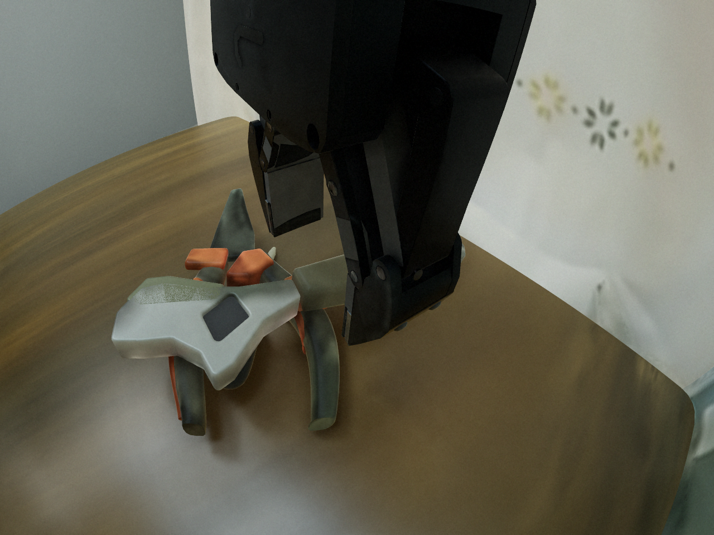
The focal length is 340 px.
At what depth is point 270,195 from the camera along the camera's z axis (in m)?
0.144

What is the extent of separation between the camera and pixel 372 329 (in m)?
0.103

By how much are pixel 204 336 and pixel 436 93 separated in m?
0.114

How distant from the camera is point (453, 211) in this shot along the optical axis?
0.254 feet

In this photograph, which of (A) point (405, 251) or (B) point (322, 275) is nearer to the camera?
(A) point (405, 251)

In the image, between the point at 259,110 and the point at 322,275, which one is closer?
the point at 259,110

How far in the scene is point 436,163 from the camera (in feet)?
0.197

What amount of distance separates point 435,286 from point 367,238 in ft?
0.077

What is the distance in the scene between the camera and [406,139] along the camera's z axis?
74 mm

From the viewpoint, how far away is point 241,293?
5.52 inches

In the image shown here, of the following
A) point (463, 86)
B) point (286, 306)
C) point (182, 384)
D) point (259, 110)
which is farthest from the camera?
point (286, 306)

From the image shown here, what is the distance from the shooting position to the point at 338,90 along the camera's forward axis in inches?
1.90

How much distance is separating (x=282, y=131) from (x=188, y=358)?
98 millimetres

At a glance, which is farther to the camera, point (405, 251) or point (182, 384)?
point (182, 384)

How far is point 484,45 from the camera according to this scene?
61 millimetres

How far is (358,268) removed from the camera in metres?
0.095

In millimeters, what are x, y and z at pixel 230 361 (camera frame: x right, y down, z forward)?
(-46, 35, 116)

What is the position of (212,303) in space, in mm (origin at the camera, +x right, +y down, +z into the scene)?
(-60, 15, 132)

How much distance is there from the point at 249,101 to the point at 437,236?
60 millimetres

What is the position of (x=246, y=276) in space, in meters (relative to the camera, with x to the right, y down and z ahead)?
(-0.055, 0.005, 0.166)

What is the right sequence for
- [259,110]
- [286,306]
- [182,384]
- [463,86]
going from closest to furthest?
[463,86] < [259,110] < [182,384] < [286,306]
